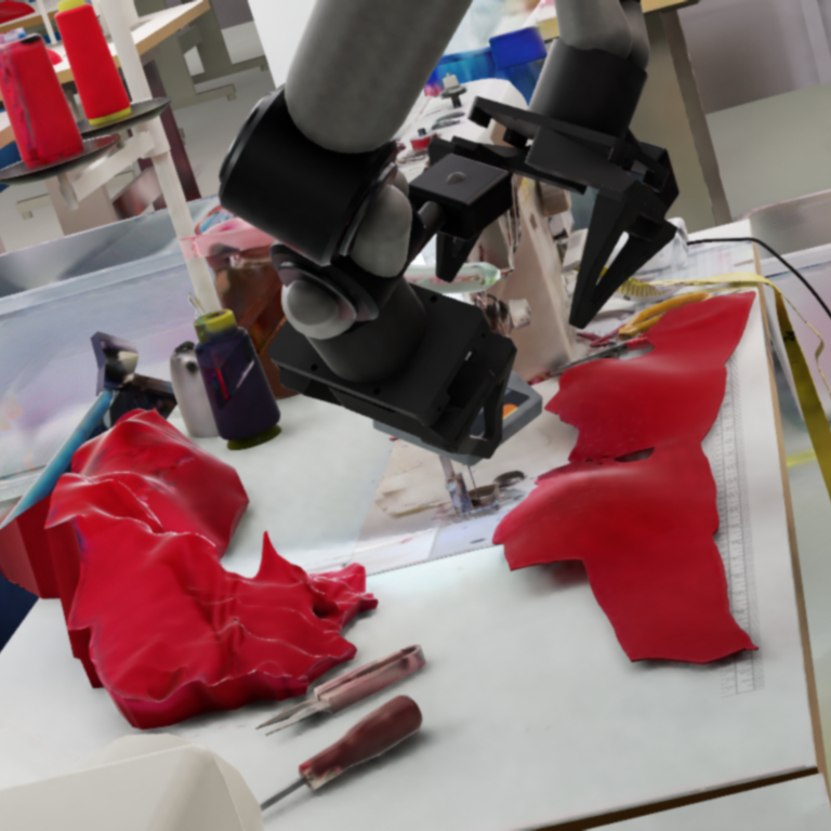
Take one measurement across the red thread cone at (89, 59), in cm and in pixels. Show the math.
Actual size ≈ 3.6 cm
Edge pixels: (70, 66), (110, 52)
Size in the image = √((110 - 70)² + (66 - 52)²) = 42 px
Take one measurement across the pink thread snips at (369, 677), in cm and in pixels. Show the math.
Actual size ≈ 9.1 cm
Edge pixels: (282, 721), (423, 651)
Size in the image = √((423 - 282)² + (721 - 651)²) = 157 px
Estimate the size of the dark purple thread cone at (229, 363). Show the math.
Actual size ≈ 11.7 cm
Edge pixels: (212, 311), (256, 445)
Size in the image = √((256 - 212)² + (445 - 311)²) = 141 px
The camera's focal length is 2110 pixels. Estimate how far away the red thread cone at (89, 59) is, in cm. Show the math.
Distance = focal length × actual size / size in the image = 2110 × 3.6 / 42 = 180.9 cm
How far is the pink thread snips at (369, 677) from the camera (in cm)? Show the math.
Distance = focal length × actual size / size in the image = 2110 × 9.1 / 157 = 122.3 cm
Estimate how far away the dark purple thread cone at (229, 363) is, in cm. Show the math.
Distance = focal length × actual size / size in the image = 2110 × 11.7 / 141 = 175.1 cm
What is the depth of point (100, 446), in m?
1.601
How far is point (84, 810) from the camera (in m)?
0.649
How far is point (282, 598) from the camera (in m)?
1.299
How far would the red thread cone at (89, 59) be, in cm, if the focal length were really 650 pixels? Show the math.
Distance = focal length × actual size / size in the image = 650 × 3.6 / 42 = 55.7 cm
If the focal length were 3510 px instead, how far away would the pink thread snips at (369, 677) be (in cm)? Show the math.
Distance = focal length × actual size / size in the image = 3510 × 9.1 / 157 = 203.4 cm
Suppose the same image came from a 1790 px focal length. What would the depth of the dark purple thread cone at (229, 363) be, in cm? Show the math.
Distance = focal length × actual size / size in the image = 1790 × 11.7 / 141 = 148.5 cm
